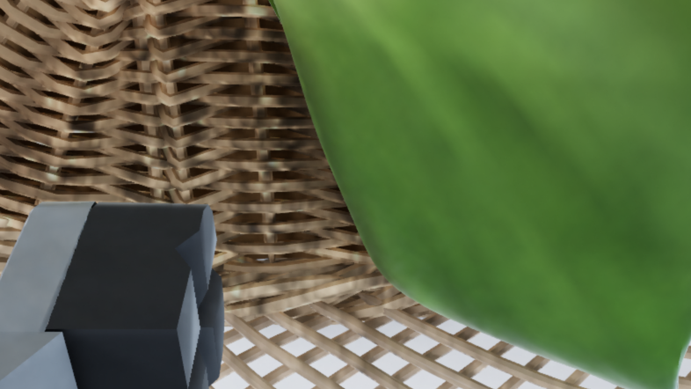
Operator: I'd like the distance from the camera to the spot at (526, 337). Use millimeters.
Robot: 172 millimeters.
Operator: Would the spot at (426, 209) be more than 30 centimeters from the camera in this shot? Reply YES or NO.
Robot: NO.
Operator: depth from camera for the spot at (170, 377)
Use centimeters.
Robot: 7 centimeters.
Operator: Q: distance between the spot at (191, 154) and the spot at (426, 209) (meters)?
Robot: 0.06 meters.
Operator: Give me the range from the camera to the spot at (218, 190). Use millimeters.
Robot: 203 millimeters.
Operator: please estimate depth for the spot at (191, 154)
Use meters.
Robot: 0.20 meters.
